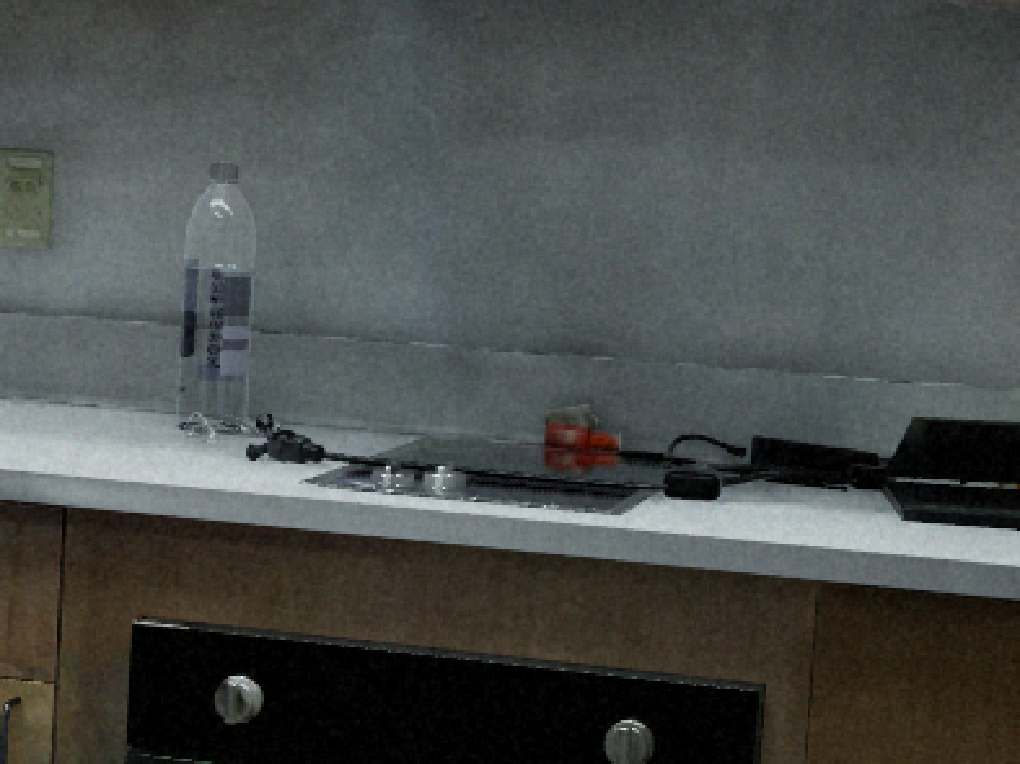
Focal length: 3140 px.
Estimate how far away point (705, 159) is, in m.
3.421
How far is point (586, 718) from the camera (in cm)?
286.9
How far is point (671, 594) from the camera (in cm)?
285.8
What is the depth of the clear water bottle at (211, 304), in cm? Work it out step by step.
Real span ~ 7.6 cm
Opposite edges: (181, 303), (250, 307)
Span in pixels = sqrt((250 - 181)**2 + (307 - 303)**2) = 69 px
Depth = focal length * real span / span in pixels = 3140 * 7.6 / 69 = 345.9 cm
